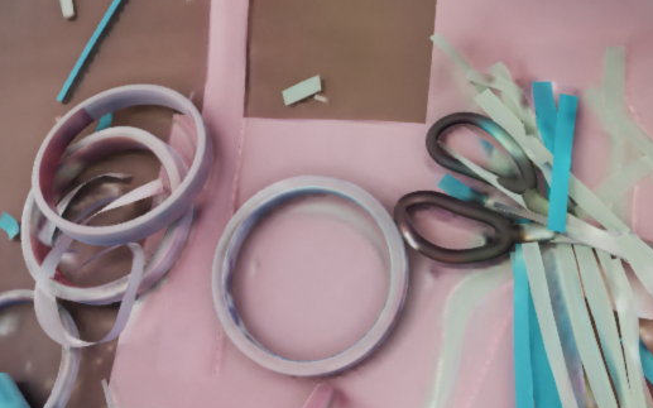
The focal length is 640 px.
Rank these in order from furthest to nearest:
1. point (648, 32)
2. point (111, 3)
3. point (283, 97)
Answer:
point (111, 3) → point (283, 97) → point (648, 32)

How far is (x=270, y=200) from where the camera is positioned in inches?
11.73

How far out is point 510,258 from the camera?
26.7 centimetres

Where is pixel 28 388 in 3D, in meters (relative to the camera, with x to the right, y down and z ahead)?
(-0.146, 0.090, 0.319)

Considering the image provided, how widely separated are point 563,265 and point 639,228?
0.034 meters

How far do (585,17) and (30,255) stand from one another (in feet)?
0.947

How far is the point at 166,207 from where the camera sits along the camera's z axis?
0.293 metres

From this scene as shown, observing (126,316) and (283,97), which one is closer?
(126,316)

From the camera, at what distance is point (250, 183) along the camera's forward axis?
1.031ft

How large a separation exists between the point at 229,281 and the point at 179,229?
0.116 feet

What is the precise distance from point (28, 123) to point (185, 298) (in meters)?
0.151

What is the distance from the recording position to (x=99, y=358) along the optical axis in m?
0.313

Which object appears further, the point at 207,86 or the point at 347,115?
the point at 207,86

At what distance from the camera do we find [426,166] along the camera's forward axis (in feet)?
0.956

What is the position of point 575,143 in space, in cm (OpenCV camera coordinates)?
(10.8, -2.6, 27.6)

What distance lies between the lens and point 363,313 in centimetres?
28.1

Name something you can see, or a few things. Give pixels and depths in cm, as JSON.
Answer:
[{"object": "scissors", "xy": [486, 252], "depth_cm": 26.5}, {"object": "pale tape roll", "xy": [368, 202], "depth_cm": 28.4}]

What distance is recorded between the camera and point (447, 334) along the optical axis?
0.268m
